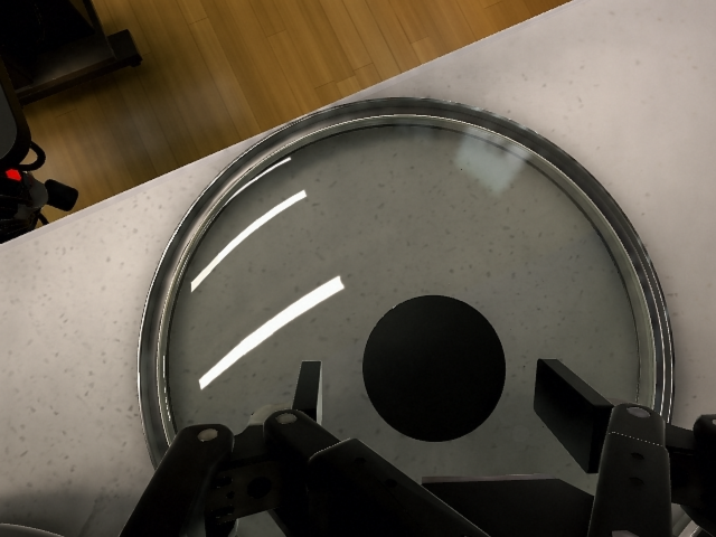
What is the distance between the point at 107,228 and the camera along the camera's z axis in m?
0.239

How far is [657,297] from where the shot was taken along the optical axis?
23.6 cm

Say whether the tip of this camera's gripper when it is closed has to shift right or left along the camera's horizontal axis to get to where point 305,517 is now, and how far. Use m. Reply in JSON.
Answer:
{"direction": "left", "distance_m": 0.038}

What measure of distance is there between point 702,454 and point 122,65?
50.00 inches

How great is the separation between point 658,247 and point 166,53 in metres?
1.239

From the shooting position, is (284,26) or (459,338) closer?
(459,338)

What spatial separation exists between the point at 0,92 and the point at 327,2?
1.073 meters

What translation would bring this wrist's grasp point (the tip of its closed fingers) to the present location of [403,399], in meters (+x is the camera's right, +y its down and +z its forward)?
(-0.007, 0.011, 0.002)

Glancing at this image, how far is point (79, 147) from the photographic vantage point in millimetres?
1104

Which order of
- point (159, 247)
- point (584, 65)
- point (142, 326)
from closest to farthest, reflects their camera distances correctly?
point (142, 326)
point (159, 247)
point (584, 65)

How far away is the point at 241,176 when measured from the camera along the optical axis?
23.4cm

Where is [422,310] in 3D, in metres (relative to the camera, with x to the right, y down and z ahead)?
(0.026, 0.017, 0.177)

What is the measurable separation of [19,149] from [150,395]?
20.7 cm

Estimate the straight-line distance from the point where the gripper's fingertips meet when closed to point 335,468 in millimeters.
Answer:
88

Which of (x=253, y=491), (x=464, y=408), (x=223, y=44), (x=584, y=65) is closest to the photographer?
(x=253, y=491)

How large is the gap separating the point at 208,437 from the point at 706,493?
12.3 cm

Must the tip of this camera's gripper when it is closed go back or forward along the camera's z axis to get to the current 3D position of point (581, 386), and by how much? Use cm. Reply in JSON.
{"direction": "back", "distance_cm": 3.4}

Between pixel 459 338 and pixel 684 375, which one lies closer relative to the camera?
pixel 459 338

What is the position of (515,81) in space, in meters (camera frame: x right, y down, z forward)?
(0.093, -0.111, 0.259)

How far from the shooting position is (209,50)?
1.147m

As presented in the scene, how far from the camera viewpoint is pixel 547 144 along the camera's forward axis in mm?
241

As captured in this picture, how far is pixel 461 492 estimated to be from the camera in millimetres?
90

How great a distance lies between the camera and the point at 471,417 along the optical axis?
17.4cm

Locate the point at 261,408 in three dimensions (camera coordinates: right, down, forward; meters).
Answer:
(-0.028, 0.041, 0.127)

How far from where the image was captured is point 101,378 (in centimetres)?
23.1

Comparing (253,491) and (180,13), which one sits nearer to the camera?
(253,491)
